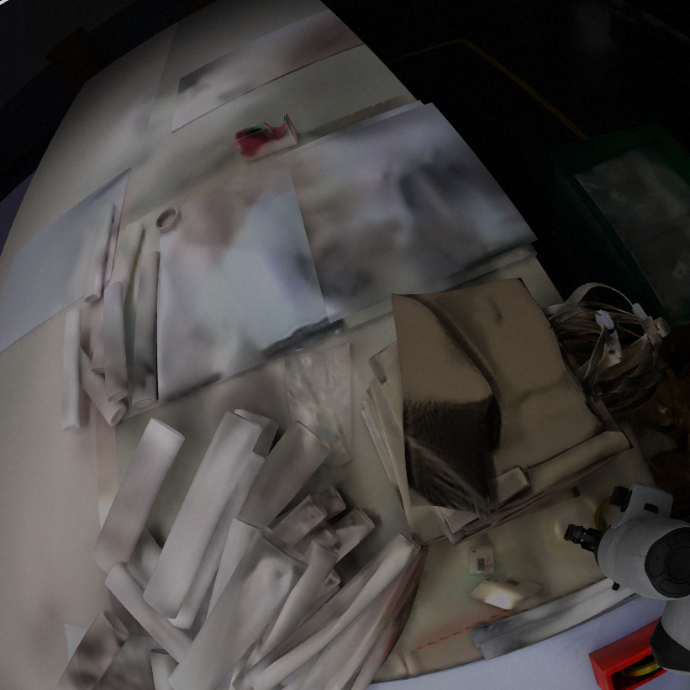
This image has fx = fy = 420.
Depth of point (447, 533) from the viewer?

0.563 m

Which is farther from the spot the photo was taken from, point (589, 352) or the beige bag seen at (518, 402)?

point (589, 352)

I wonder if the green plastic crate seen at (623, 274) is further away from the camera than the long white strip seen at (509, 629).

yes

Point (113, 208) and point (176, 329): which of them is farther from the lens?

point (113, 208)

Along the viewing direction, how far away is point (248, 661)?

0.592 m

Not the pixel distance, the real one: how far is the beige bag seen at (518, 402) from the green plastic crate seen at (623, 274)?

0.940 m

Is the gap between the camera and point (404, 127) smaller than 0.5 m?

no

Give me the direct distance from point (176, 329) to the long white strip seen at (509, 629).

1.045 m

